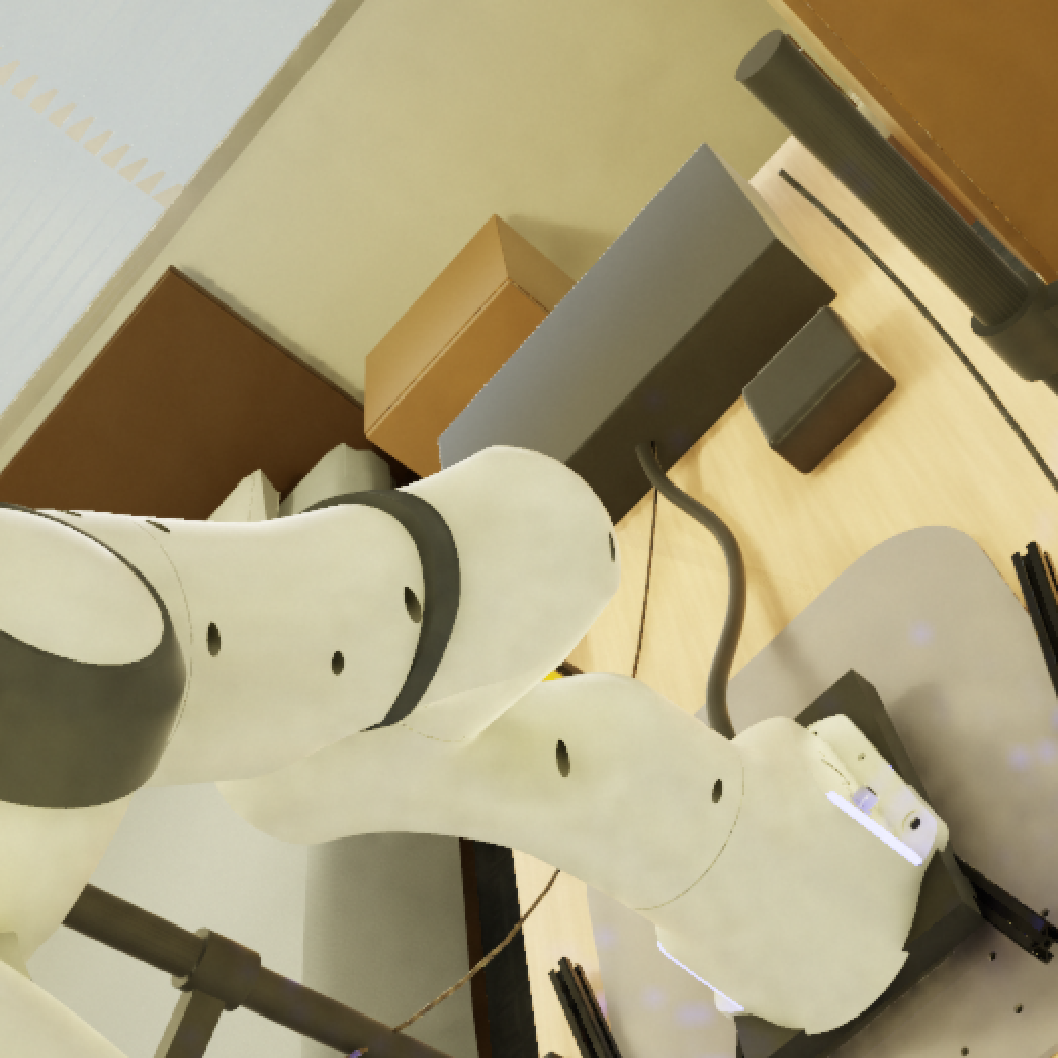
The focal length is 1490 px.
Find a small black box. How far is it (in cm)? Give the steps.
Pixel: (802, 385)
Edges: (766, 440), (865, 341)
Size in the image = √((865 - 766)² + (440 - 341)²) = 140 px
Actual size ≈ 12.1 cm
Depth = focal length × actual size / size in the image = 1490 × 12.1 / 140 = 128.8 cm
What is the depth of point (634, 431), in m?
1.481
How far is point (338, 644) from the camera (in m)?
0.626
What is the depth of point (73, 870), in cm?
43.2
